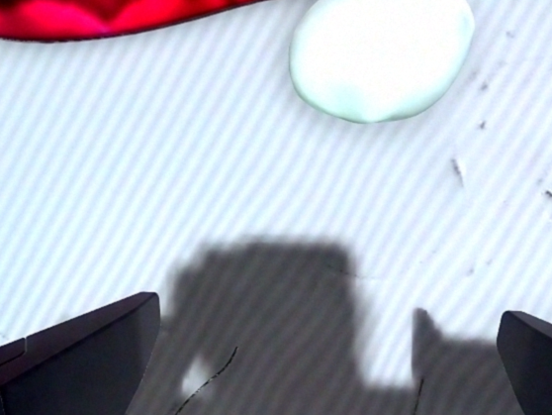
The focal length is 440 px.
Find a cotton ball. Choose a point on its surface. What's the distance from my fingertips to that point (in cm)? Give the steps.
Where the fingertips would meet: pixel (327, 321), depth ≈ 11.0 cm
Cotton ball: pixel (377, 19), depth ≈ 13.7 cm
Ahead = object depth - fingertip depth = 13.7 - 11.0 = 2.7 cm
Right of the fingertips ≈ 1.8 cm
Down from the fingertips ≈ -9.0 cm
Straight-line distance = √(ahead² + right² + down²) = √(2.7² + 1.8² + (-9.0)²) = 9.6 cm
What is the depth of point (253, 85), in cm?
17.7
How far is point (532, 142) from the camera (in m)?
0.174
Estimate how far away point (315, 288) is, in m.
0.179
